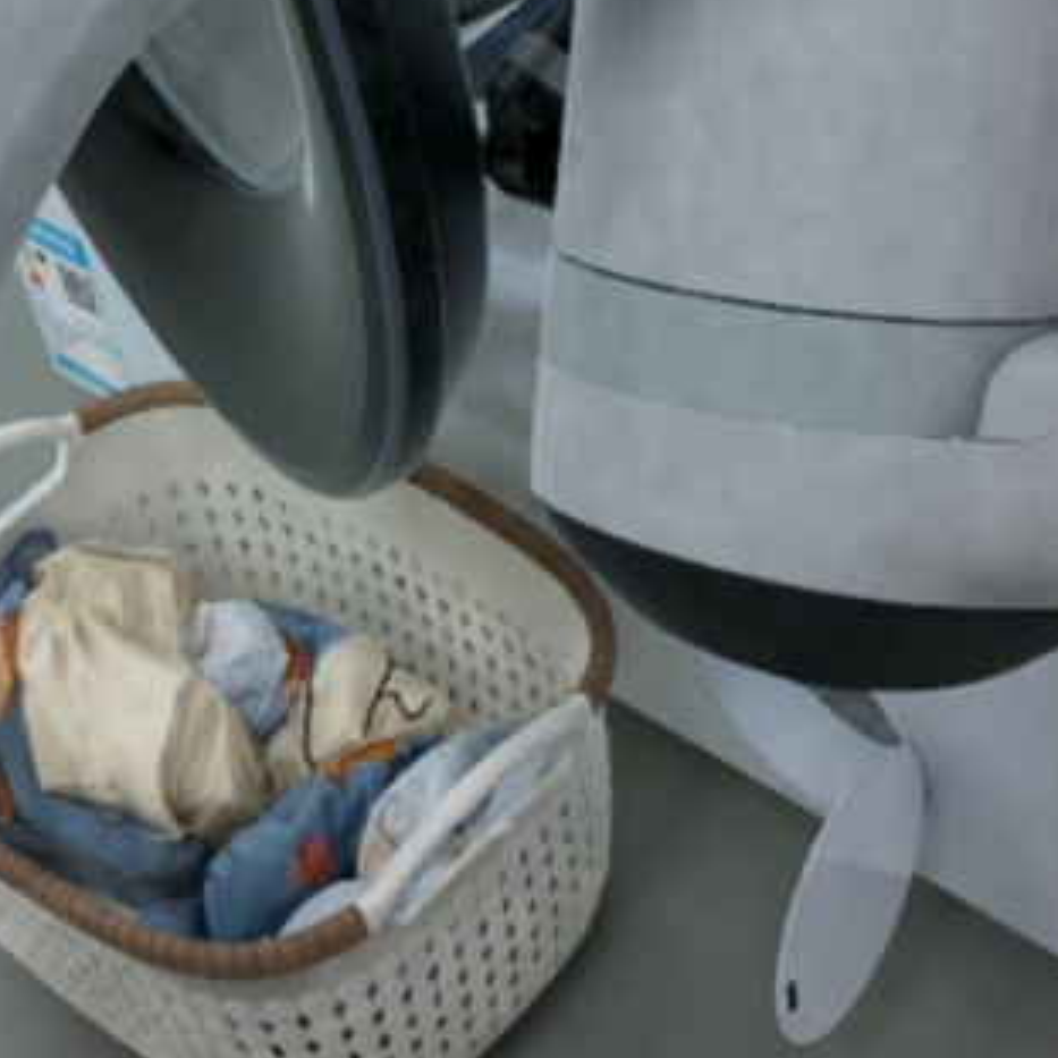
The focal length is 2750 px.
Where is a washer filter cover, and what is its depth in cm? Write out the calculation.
Pixel: (858, 831)
Opposite edges: (800, 1043), (899, 748)
Size in pixels = √((899 − 800)² + (1043 − 748)²) = 311 px
Physical size ≈ 10.8 cm
Depth = focal length × physical size / size in pixels = 2750 × 10.8 / 311 = 95.5 cm
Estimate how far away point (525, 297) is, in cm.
100.7
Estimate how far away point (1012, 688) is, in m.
0.91
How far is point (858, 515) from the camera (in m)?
0.45
